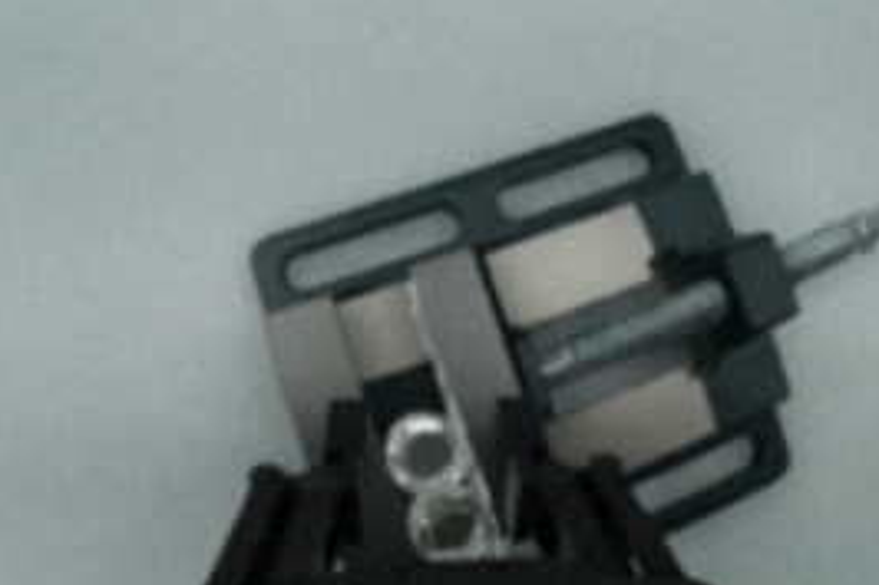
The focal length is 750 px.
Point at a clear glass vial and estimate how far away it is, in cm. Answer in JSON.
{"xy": [427, 437], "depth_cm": 20.3}
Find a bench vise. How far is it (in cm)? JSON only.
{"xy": [642, 216], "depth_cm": 22.4}
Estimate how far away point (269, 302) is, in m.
0.233
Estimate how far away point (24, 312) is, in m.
0.242
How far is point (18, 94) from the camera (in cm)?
26.4
